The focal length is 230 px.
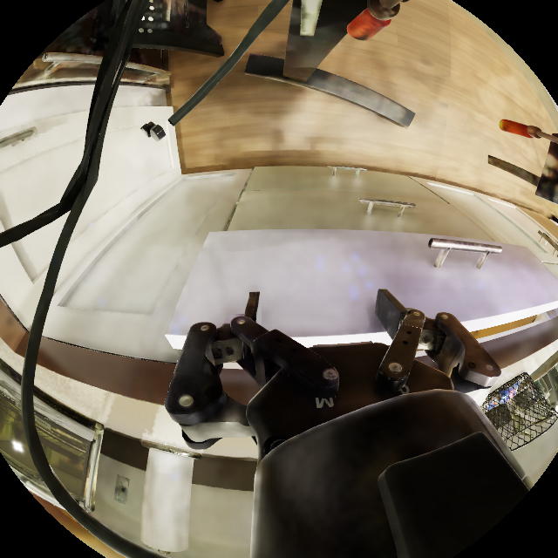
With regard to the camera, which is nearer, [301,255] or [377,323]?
[377,323]

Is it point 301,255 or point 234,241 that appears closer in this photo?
point 301,255

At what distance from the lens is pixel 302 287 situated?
7.35 inches

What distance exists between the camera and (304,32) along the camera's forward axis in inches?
5.38

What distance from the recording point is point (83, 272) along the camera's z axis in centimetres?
28.6

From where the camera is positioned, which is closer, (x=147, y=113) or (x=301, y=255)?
(x=301, y=255)

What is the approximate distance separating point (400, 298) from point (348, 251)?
0.077 metres

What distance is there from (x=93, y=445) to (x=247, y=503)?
1.535ft

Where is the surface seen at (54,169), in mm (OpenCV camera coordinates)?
(-381, -186, 214)

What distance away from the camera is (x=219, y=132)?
2.532ft

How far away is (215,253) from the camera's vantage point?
227mm

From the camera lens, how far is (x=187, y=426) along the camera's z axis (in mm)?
61

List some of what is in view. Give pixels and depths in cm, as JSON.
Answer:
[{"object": "drawer", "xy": [352, 181], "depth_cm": 59.4}, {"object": "cabinet door", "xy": [513, 208], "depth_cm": 69.0}, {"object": "paper towel roll", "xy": [171, 494], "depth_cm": 32.4}]

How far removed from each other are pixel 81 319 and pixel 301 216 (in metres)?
0.386

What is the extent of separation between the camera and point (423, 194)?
55.5 cm

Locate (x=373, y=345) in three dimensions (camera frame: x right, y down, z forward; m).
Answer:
(0.044, 0.031, 0.095)

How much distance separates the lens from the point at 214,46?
47.4cm

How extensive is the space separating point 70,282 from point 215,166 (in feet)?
2.573
